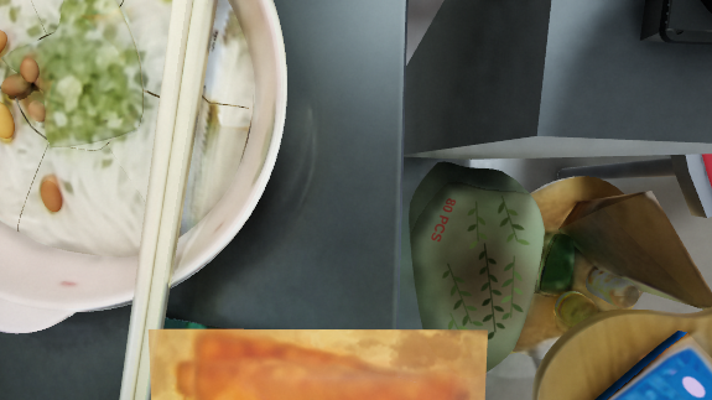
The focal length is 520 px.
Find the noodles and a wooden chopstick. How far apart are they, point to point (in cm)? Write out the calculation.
Noodles: at (88, 108), depth: about 18.7 cm
Wooden chopstick: at (207, 8), depth: about 16.2 cm
Difference across the image: about 5.5 cm
Depth difference = 18.7 - 16.2 = 2.5 cm
Straight-line distance = sqrt(difference across the image^2 + depth difference^2) = sqrt(5.5^2 + 2.5^2) = 6.0 cm
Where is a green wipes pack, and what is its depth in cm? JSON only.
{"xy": [462, 285], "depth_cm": 63.9}
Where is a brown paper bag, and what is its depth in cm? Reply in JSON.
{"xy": [637, 232], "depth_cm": 55.7}
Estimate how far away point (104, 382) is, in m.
0.25
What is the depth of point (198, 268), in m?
0.18
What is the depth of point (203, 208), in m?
0.20
